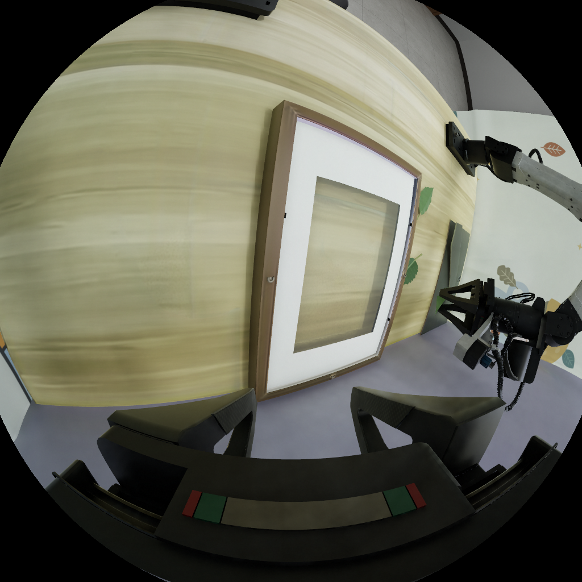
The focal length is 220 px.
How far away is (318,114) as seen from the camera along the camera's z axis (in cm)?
16.0

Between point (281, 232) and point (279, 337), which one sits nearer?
point (281, 232)

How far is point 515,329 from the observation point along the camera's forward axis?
212 mm

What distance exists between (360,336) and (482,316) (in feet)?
0.69

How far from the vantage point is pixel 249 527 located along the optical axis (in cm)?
1.5

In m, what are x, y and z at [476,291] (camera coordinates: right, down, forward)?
(0.302, 0.001, 0.266)

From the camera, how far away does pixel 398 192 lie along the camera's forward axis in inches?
9.95

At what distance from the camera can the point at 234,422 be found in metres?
0.06

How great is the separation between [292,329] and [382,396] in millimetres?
172

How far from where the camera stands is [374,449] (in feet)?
0.24

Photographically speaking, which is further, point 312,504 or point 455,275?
point 455,275

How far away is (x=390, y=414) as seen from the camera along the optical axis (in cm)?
6.0

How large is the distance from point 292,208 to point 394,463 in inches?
7.71

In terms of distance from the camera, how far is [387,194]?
24.3 cm

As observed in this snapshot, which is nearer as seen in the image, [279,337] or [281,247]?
[281,247]

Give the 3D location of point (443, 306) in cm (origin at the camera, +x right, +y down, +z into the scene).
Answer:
(28.6, 2.8, 34.1)

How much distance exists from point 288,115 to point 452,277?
558 mm
